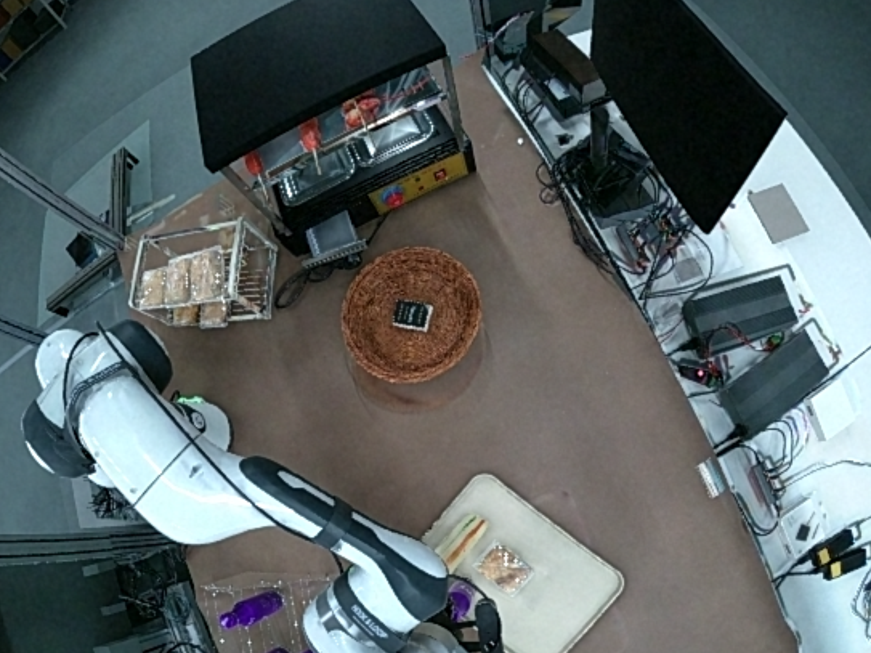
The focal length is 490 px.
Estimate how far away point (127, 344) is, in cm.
46.8
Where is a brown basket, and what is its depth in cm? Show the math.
Position in the image: (462, 289)
Edge pixels: (341, 315), (481, 315)
Apparent size = 481 - 341 = 140 px
True size ≈ 29.7 cm
Depth = focal length × true size / apparent size = 490 × 29.7 / 140 = 104.0 cm
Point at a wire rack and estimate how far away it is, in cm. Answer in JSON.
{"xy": [255, 230], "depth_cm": 106.1}
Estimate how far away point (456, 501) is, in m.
0.92
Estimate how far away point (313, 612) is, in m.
0.44
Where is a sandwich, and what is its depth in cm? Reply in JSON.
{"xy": [453, 549], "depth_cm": 82.1}
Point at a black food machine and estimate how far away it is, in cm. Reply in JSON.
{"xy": [355, 32], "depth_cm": 80.3}
